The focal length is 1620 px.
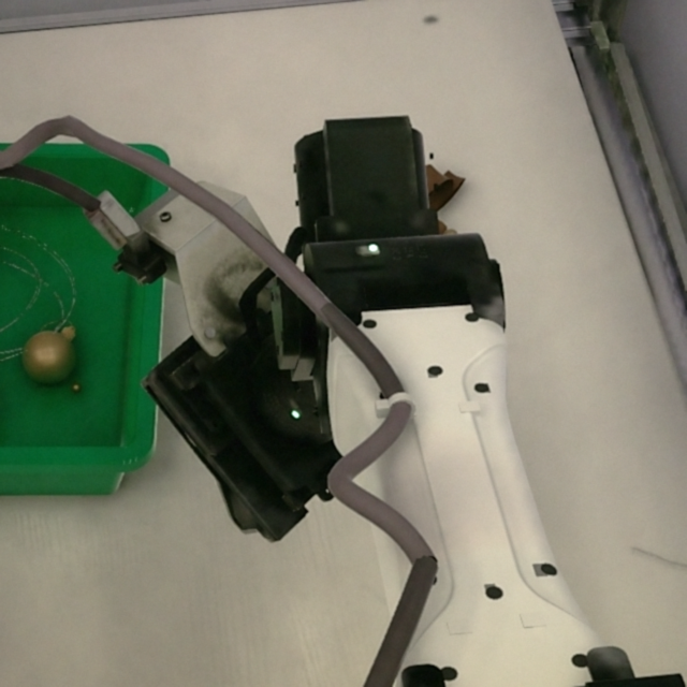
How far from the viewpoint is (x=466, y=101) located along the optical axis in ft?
3.909

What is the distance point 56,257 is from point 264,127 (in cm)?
18.8

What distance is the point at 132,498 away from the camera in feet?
3.250

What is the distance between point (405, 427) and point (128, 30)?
76.8 cm

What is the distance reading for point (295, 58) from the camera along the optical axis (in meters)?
1.212

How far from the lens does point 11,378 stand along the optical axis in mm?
1027

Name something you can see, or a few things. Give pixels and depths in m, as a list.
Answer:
- small gold ball ornament (54, 350): 1.002 m

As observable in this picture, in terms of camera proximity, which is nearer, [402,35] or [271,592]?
[271,592]

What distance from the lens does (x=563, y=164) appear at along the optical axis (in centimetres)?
115.8

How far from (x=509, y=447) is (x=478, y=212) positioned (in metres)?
0.624

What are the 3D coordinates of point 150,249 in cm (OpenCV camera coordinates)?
(-9.0, -4.4, 76.1)

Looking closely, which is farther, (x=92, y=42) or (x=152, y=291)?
(x=92, y=42)

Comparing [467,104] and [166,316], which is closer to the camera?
[166,316]

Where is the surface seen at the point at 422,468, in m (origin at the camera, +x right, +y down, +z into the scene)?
(0.025, 0.039, 0.510)

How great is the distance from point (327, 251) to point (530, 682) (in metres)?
0.215

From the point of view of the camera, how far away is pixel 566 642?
1.478ft

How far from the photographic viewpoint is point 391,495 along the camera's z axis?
505 mm

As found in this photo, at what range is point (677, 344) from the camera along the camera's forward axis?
1096 mm
